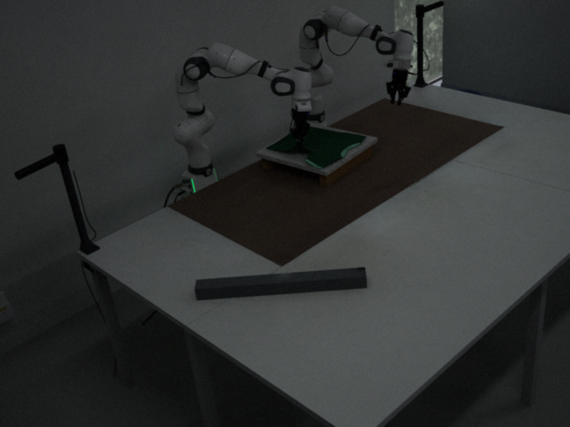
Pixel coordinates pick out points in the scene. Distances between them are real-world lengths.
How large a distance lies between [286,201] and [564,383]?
4.730ft

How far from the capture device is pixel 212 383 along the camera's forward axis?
327.0cm

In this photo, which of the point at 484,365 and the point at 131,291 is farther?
the point at 484,365

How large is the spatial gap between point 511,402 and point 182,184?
6.029ft

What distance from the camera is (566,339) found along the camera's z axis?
10.792 feet

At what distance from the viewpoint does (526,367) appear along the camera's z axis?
2.872m

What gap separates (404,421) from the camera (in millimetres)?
2956

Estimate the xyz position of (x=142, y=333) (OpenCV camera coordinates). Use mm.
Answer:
(-736, 622, 3639)

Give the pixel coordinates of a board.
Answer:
[333, 170]

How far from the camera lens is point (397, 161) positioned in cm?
338.8

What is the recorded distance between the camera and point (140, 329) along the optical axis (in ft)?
12.037

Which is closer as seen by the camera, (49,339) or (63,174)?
(63,174)

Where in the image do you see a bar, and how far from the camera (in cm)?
[358, 282], 252.2 cm

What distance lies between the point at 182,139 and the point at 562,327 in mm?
2013

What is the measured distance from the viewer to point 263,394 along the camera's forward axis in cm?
317.5

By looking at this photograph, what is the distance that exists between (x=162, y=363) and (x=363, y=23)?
1.946 metres

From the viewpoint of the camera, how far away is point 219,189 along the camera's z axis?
10.870 feet

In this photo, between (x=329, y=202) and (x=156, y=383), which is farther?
(x=156, y=383)

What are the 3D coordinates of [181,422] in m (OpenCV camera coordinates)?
(-0.453, 0.912, 3.077)
